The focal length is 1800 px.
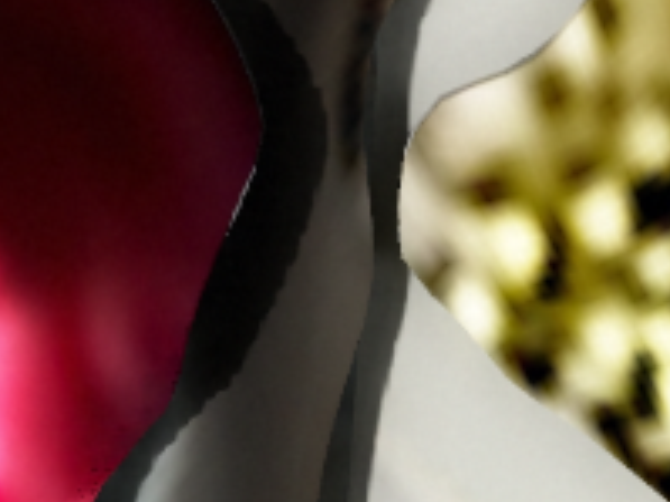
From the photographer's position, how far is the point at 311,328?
9.1cm

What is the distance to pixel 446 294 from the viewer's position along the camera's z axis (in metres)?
0.094

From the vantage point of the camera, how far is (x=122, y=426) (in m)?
0.082

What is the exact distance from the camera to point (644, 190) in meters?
0.093

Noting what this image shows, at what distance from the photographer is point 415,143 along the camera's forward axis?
0.094m

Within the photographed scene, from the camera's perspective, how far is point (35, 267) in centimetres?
8.2

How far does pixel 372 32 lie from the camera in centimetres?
9.3

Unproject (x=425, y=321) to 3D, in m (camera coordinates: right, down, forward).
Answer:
(0.005, 0.004, 0.096)

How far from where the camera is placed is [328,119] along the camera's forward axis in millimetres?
91

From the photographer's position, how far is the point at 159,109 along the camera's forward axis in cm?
8.4

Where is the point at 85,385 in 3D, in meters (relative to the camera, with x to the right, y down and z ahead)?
(-0.011, 0.006, 0.082)
